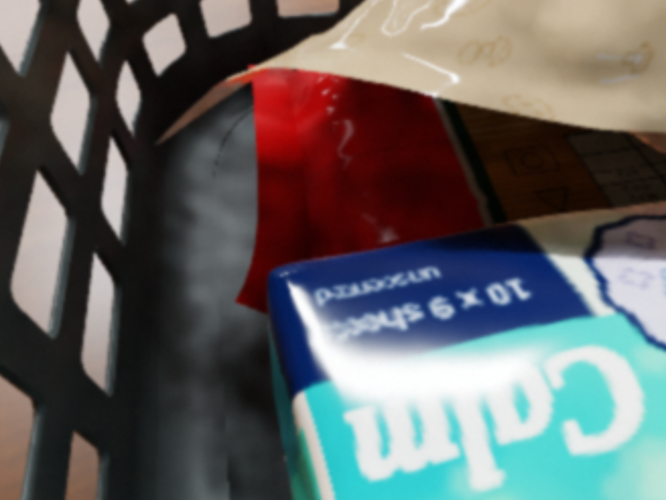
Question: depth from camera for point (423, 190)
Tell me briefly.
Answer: The camera sees point (423, 190) at a depth of 12.5 cm.

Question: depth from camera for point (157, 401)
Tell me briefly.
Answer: The camera sees point (157, 401) at a depth of 11.9 cm.

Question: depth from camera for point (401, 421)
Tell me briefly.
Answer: The camera sees point (401, 421) at a depth of 6.5 cm.

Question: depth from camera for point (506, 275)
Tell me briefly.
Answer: The camera sees point (506, 275) at a depth of 7.8 cm.

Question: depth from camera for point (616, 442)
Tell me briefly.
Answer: The camera sees point (616, 442) at a depth of 6.2 cm.

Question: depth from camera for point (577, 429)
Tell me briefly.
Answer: The camera sees point (577, 429) at a depth of 6.3 cm.

